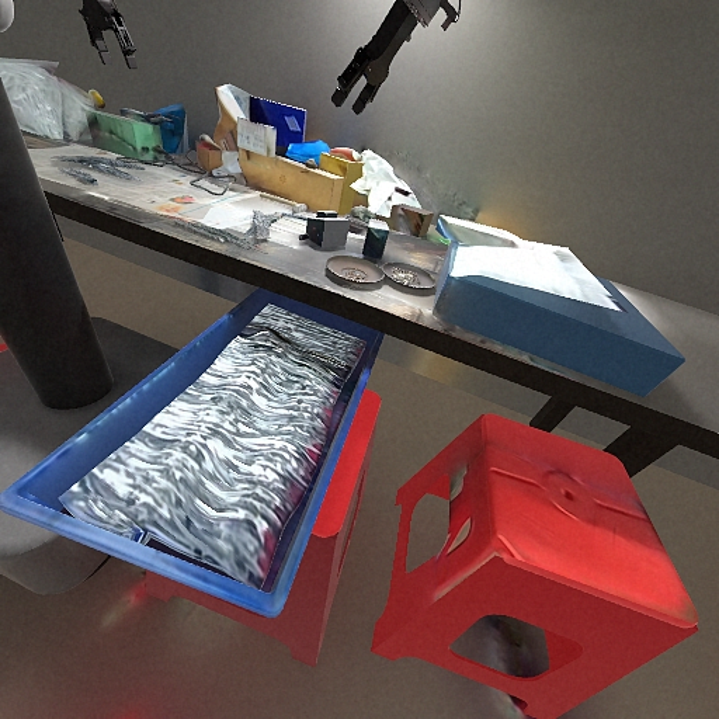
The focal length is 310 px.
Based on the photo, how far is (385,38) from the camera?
1.497 feet

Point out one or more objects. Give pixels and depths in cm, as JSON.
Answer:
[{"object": "mustard box", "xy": [344, 163], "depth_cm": 85.9}, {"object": "blue crate", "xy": [45, 482], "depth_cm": 31.3}, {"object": "brown block", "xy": [419, 218], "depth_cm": 89.4}, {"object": "red stool", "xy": [598, 601], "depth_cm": 42.7}, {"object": "blue box", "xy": [542, 299], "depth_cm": 50.9}]

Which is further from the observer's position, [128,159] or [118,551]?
[128,159]

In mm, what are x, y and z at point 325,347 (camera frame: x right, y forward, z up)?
(-68, 615, 24)

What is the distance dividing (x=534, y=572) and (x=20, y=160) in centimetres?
91.2

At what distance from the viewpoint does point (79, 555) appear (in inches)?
22.36

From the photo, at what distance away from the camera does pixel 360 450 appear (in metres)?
0.498

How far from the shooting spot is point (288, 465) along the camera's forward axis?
414 millimetres

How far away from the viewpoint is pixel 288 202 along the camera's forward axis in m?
0.883

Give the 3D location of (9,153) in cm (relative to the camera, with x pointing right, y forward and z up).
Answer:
(-47.3, 42.1, 27.8)

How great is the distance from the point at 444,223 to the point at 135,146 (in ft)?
3.034

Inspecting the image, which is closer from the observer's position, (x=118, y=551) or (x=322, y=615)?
(x=118, y=551)

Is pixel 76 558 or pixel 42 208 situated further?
pixel 76 558

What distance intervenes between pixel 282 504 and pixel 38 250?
550 millimetres

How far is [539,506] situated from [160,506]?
52.9 centimetres

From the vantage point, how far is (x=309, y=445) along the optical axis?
450 mm

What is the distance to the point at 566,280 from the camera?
0.509 meters

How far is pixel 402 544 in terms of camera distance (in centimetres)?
75.3
